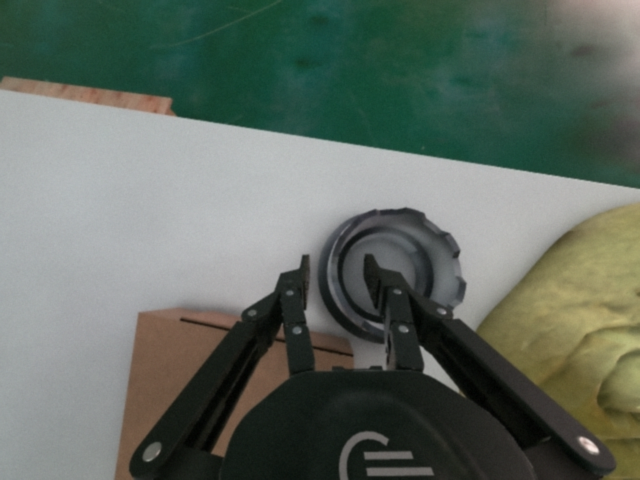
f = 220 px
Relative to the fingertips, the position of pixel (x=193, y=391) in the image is lower.
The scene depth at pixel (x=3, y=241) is 244 mm.
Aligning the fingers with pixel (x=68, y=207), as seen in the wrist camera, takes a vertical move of 20 mm up.
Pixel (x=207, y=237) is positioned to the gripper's left.
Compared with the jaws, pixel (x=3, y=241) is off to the left.
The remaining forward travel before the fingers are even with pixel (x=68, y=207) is 99 mm.
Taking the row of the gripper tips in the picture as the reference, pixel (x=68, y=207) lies above it.
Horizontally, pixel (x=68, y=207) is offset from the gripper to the left.
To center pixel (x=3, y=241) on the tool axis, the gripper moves 362 mm left and 14 mm down.
